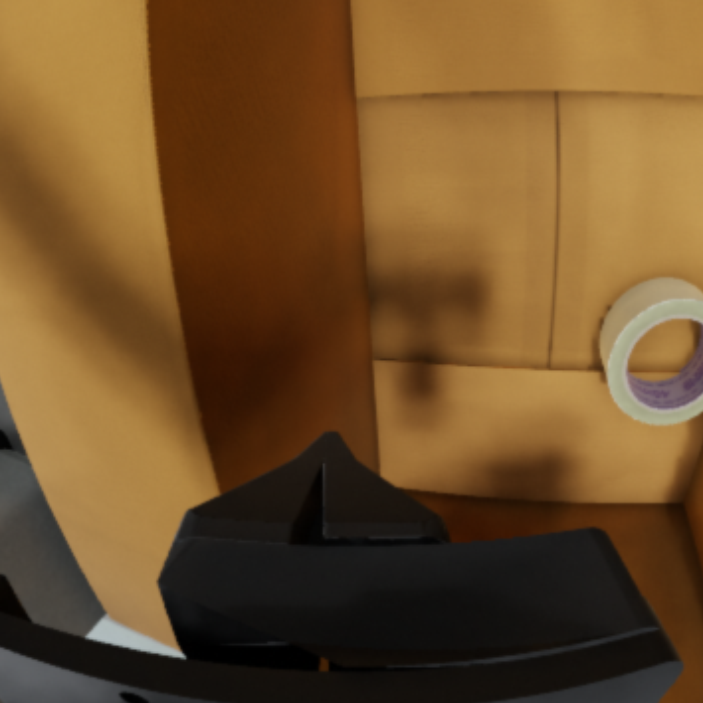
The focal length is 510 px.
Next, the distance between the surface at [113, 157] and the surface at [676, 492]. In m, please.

0.529

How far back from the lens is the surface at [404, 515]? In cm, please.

8.1

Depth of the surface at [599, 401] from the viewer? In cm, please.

40.6

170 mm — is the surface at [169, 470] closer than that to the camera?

Nope

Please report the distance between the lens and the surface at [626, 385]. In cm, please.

34.5

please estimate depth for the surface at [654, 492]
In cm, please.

43.1

